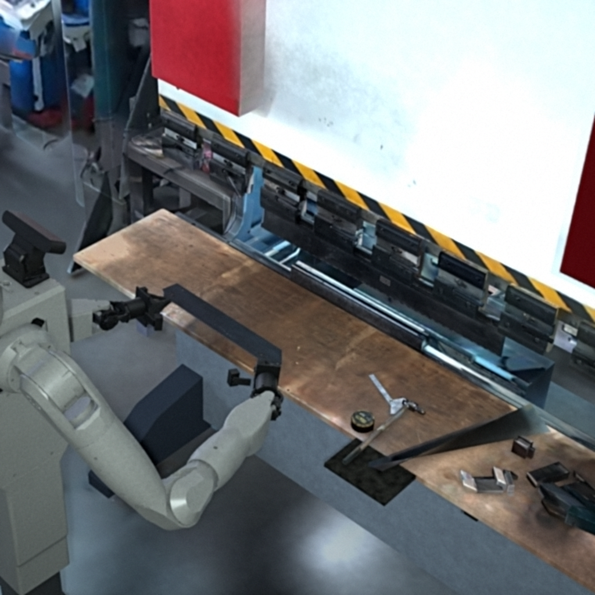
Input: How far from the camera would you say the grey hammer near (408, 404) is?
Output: Around 3.13 m.
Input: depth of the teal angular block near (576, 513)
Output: Around 2.81 m.
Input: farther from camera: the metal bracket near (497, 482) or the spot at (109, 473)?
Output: The metal bracket near (497, 482).
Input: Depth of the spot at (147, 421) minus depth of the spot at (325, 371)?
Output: Around 0.83 m.
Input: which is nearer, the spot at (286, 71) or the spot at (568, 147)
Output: The spot at (568, 147).
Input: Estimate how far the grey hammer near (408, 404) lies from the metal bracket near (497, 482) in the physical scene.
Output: Around 0.35 m.
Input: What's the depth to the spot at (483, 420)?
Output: Around 3.12 m.
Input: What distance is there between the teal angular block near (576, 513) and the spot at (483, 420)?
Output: Around 0.41 m.
